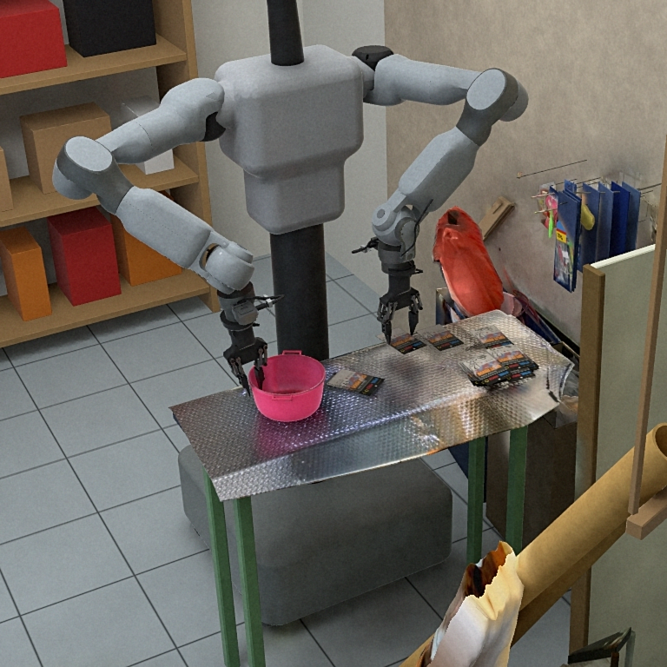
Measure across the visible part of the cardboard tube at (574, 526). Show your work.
True size: about 7.8 cm
Edges: (561, 513), (594, 547)
Size in the image = sqrt((594 - 561)^2 + (547 - 513)^2) = 47 px
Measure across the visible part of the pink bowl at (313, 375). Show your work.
True size: about 15.3 cm
Edges: (251, 386), (322, 386)
Size in the image = 322 - 251 = 71 px
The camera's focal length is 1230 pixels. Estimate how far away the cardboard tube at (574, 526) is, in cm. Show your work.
Depth = focal length * true size / size in the image = 1230 * 7.8 / 47 = 204.1 cm
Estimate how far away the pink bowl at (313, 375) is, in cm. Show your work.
Depth = focal length * true size / size in the image = 1230 * 15.3 / 71 = 265.1 cm
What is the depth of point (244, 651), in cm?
306.5
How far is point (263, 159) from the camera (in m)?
2.691
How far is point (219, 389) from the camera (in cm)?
413.1
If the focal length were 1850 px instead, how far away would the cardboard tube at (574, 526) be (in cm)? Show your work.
Depth = focal length * true size / size in the image = 1850 * 7.8 / 47 = 307.0 cm
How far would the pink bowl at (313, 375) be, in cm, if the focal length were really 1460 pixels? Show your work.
Depth = focal length * true size / size in the image = 1460 * 15.3 / 71 = 314.6 cm
